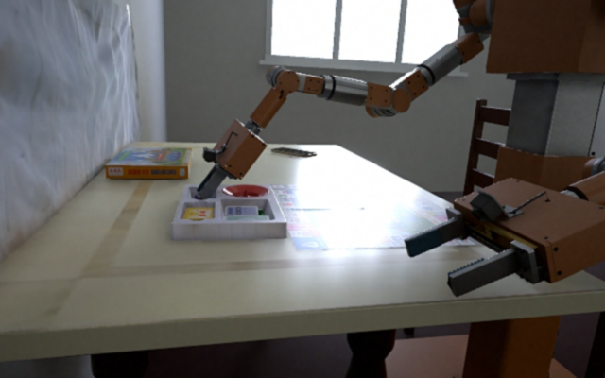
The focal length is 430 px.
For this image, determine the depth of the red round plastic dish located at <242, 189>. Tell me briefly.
It's about 0.961 m away.

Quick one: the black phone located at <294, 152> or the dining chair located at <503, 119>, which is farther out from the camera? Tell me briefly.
The dining chair lies farther out.

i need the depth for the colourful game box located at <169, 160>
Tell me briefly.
Close to 1.169 m.

